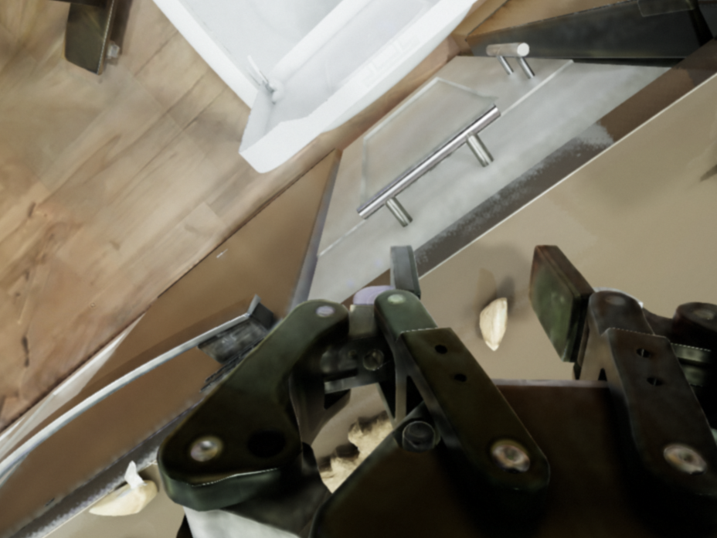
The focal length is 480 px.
Depth estimate for the small tan garlic clove near column 491, row 328, please.
around 25 cm
Am I right that point column 677, row 434 is closer to the camera than point column 29, row 486, or not?
yes
Depth reading at point column 205, row 142?
around 114 cm
Between point column 90, row 223 and point column 566, row 20, which is at greater depth?
point column 90, row 223
